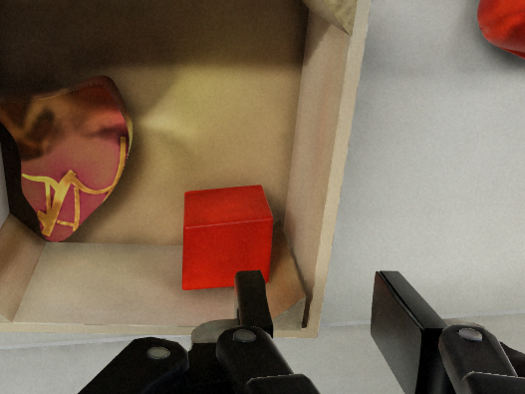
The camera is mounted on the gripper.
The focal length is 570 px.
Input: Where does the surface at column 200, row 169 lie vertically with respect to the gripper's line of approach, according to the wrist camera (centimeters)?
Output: Up: 2.3 cm.
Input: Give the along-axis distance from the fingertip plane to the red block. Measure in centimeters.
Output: 5.1 cm.
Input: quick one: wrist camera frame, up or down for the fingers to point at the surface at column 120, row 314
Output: Down.
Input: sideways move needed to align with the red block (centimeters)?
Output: Left: 2.5 cm.
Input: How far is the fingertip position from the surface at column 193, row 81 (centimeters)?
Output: 10.4 cm.
